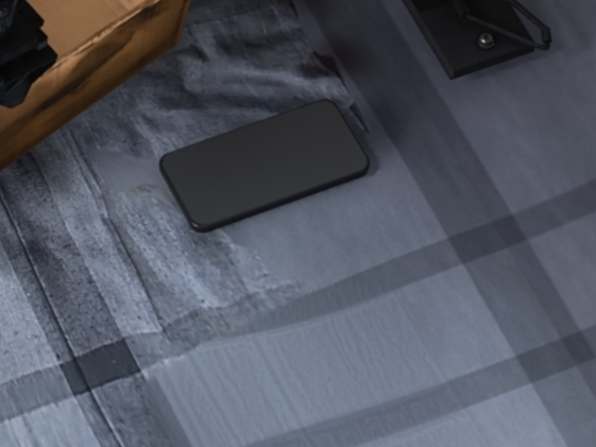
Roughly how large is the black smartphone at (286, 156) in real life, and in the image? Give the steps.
True span ≈ 15.5 cm
Edges: (174, 197), (353, 133)
Span in the image = √((353 − 174)² + (197 − 133)²) = 190 px
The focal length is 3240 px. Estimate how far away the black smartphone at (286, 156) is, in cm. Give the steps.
Distance from the camera = focal length × true span ÷ span in the image = 3240 × 15.5 ÷ 190 = 264.3 cm
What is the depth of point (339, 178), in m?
2.540
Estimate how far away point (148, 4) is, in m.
2.505
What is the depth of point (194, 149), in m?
2.550
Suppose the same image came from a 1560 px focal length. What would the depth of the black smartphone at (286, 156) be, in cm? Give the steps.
Distance from the camera = focal length × true span ÷ span in the image = 1560 × 15.5 ÷ 190 = 127.3 cm
